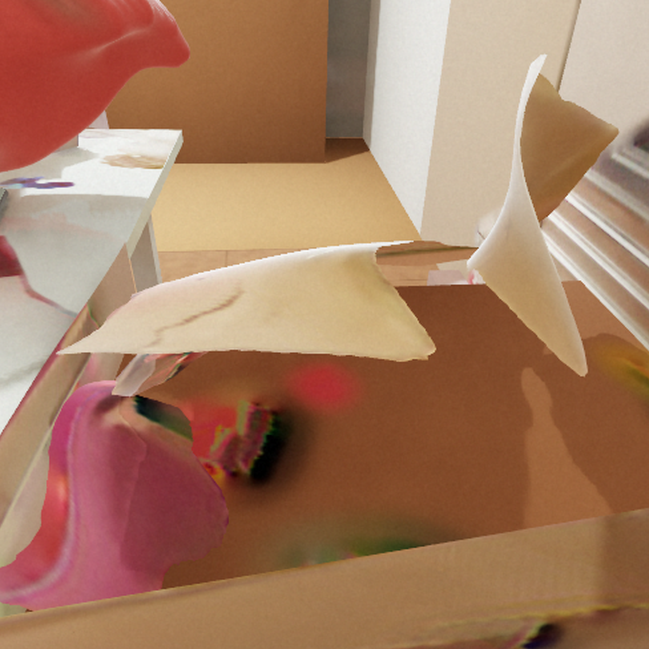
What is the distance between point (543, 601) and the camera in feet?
0.817

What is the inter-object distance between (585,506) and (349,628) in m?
0.200

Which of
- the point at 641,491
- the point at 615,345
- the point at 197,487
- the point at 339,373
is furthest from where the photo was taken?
the point at 615,345

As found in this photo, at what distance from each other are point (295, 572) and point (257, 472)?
166 mm

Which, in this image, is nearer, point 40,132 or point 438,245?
point 438,245

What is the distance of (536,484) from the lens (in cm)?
37.7

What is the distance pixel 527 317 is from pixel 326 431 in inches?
6.65

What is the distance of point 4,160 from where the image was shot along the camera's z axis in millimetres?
627

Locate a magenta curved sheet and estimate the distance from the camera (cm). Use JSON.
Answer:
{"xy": [127, 518], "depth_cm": 30.9}

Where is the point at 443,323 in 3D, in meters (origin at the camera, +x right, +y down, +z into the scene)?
(0.116, 0.000, 0.544)

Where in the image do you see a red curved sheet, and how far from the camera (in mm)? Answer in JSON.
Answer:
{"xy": [85, 44], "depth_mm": 537}

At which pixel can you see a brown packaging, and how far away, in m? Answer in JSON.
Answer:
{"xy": [330, 281], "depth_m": 0.356}

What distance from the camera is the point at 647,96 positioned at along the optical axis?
104.5cm

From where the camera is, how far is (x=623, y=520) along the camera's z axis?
22.0 cm

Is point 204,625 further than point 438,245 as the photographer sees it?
No

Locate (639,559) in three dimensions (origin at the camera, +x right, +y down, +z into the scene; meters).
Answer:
(0.136, 0.102, 0.236)

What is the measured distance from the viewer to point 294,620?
0.240 meters

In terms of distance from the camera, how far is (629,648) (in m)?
0.281

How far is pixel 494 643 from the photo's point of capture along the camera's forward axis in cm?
26.7

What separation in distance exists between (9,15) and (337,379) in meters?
0.429
